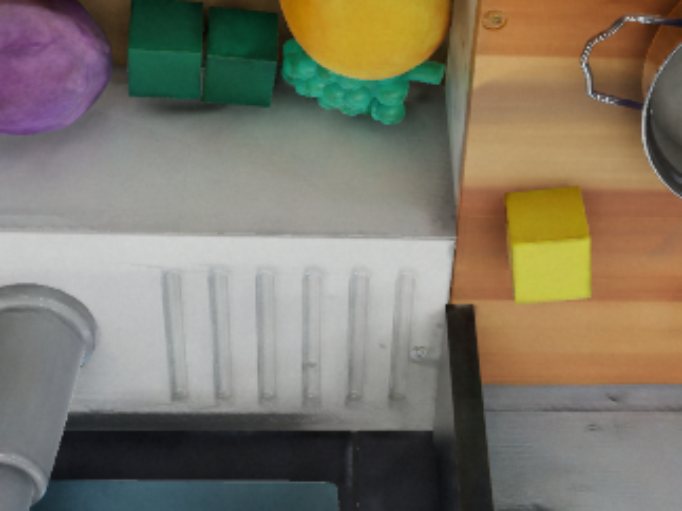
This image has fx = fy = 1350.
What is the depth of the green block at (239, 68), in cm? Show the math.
True size: about 4.1 cm
Edges: (236, 105), (244, 8)
Apparent size = sqrt((244 - 236)^2 + (105 - 8)^2) = 97 px
Distance from the camera = focal length * true size / apparent size = 1350 * 4.1 / 97 = 57.1 cm
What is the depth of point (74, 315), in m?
0.526
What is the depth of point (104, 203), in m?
0.522
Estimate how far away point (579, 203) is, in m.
0.496
